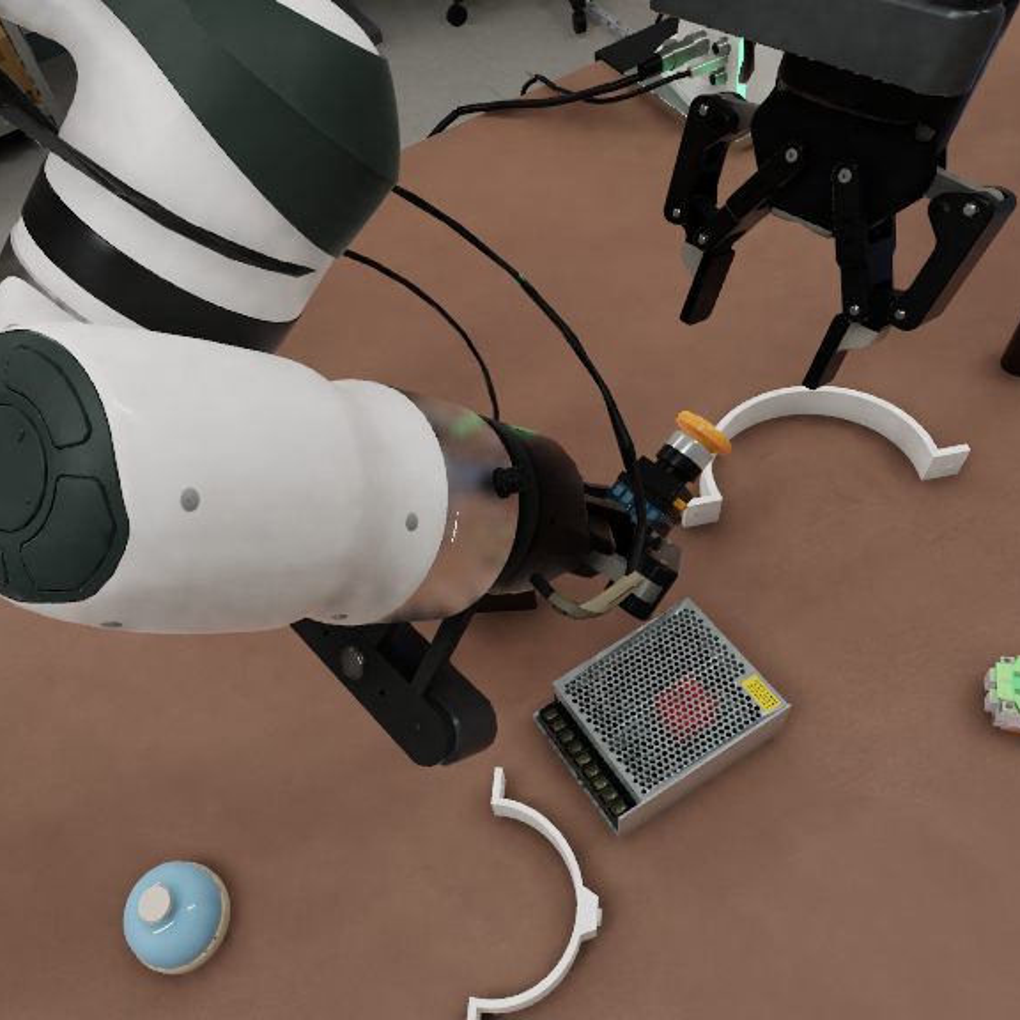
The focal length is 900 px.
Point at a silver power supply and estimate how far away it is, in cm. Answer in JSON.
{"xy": [668, 714], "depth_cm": 54.9}
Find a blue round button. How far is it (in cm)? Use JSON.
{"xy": [158, 905], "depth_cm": 53.9}
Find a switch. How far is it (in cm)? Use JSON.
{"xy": [668, 494], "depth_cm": 48.8}
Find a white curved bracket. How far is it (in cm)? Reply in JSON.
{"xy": [583, 919], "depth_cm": 51.0}
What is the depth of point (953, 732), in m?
0.55
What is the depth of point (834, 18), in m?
0.30
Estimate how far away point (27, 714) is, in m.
0.69
